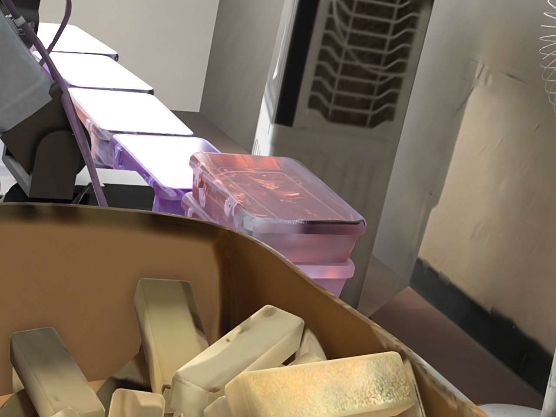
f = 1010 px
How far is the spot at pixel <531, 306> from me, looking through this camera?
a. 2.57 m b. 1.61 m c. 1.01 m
a. 2.57 m
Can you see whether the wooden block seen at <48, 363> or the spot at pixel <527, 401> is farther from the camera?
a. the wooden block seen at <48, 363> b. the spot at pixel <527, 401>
b. the spot at pixel <527, 401>
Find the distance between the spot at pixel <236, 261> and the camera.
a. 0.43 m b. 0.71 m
b. 0.71 m
